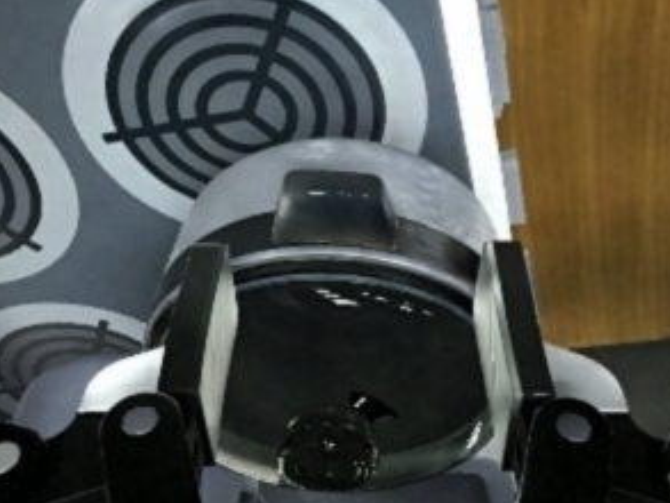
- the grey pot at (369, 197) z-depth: 7.8 inches
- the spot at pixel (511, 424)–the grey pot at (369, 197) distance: 3.5 inches
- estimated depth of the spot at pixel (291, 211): 8.0 inches
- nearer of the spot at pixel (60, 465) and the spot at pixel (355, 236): The spot at pixel (60, 465)
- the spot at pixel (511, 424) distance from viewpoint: 4.8 inches
